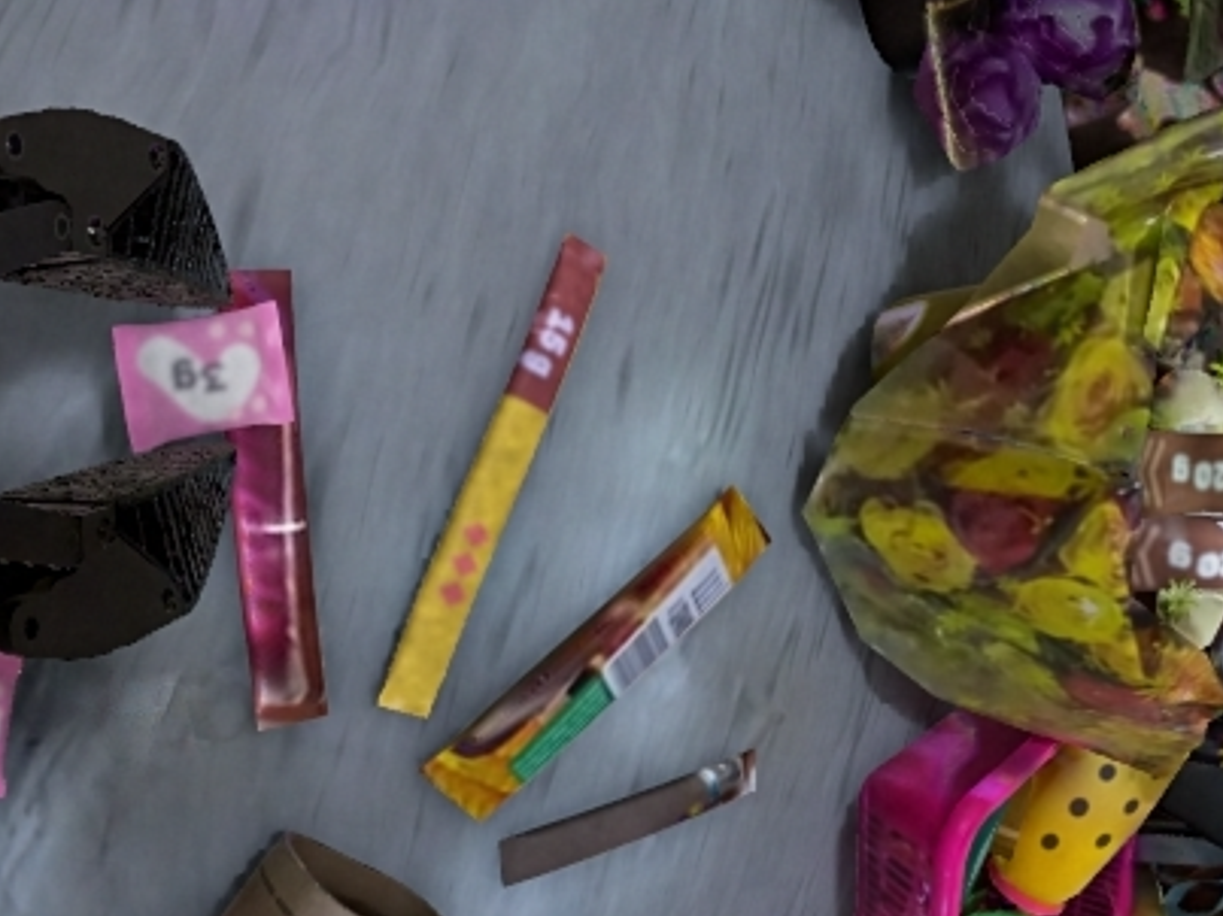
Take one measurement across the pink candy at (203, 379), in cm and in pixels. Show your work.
Real size ≈ 2.6 cm
Endpoints: (194, 318), (212, 433)
Apparent size = √((212 − 194)² + (433 − 318)²) = 116 px
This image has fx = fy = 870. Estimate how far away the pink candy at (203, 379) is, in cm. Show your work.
Depth = focal length × real size / apparent size = 870 × 2.6 / 116 = 19.5 cm
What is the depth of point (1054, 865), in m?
0.39
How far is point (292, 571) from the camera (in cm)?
24.6
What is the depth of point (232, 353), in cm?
18.9
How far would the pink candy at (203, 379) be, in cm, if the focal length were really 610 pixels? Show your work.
Depth = focal length × real size / apparent size = 610 × 2.6 / 116 = 13.7 cm
